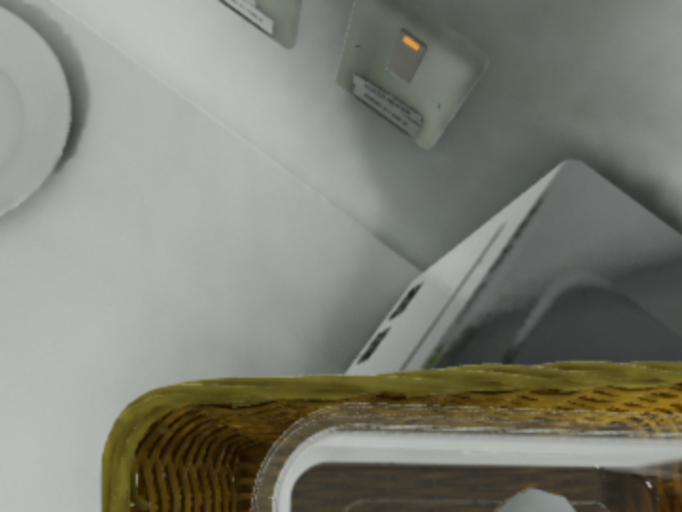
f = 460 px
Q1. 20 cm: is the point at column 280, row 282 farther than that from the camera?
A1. Yes

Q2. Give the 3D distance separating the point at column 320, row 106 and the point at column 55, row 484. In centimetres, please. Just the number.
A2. 41.0

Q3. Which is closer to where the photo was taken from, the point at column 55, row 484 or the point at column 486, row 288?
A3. point at column 486, row 288

